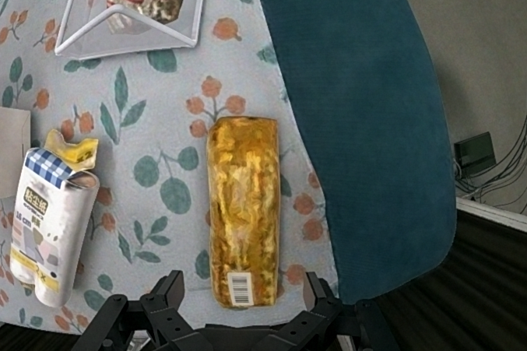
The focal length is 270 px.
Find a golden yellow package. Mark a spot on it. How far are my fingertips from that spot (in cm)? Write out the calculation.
Where the fingertips would meet: at (243, 281), depth ≈ 17.7 cm
Golden yellow package: at (236, 189), depth ≈ 22.8 cm
Forward = object depth − fingertip depth = 22.8 − 17.7 = 5.1 cm
Right of the fingertips ≈ -0.8 cm
Down from the fingertips ≈ -6.0 cm
Straight-line distance = √(forward² + right² + down²) = √(5.1² + (-0.8)² + (-6.0)²) = 7.9 cm
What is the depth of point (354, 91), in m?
0.255
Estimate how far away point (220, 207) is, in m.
0.230
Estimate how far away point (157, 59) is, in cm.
25.2
